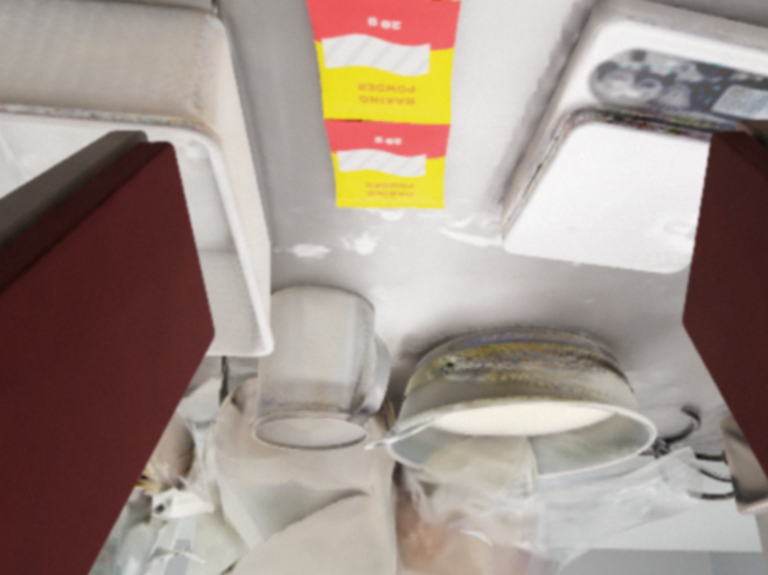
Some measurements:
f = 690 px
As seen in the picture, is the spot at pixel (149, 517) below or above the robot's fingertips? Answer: Below.
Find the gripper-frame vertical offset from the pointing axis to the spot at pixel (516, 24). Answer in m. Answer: Down by 0.017 metres.
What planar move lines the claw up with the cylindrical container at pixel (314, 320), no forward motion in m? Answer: Left by 0.101 metres, down by 0.238 metres.
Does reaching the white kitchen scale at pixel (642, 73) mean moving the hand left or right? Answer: Right.
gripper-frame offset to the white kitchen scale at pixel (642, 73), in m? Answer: Right by 0.086 metres, down by 0.036 metres, forward by 0.244 metres.
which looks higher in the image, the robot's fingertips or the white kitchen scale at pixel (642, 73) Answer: The white kitchen scale at pixel (642, 73).
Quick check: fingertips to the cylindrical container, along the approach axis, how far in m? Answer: ~0.364 metres.
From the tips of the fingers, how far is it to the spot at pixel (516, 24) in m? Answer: ~0.263 metres.
